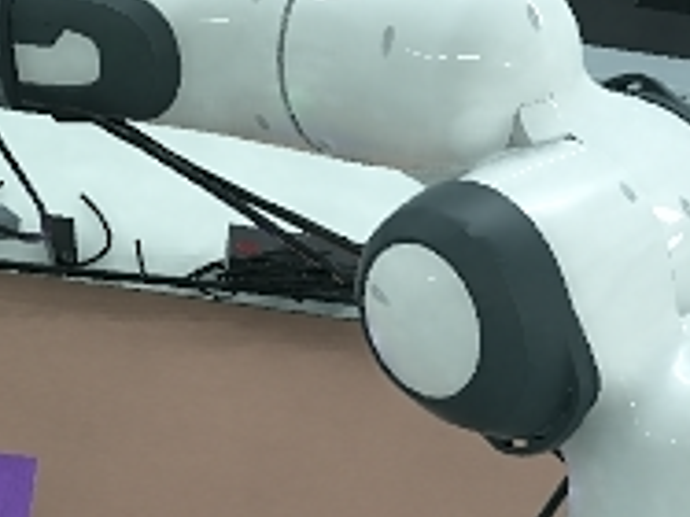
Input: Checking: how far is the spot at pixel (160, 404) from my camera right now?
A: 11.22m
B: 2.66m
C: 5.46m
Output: B
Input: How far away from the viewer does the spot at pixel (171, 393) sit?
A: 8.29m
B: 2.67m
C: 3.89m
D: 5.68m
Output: B
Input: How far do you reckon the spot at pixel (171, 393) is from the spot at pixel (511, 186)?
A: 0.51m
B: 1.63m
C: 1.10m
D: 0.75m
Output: C
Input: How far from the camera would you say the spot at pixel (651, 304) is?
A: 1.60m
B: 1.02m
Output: A
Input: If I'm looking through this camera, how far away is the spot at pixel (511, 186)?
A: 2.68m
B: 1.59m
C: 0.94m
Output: B
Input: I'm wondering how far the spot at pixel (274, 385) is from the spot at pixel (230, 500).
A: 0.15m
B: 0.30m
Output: A
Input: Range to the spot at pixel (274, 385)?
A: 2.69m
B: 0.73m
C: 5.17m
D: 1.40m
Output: A
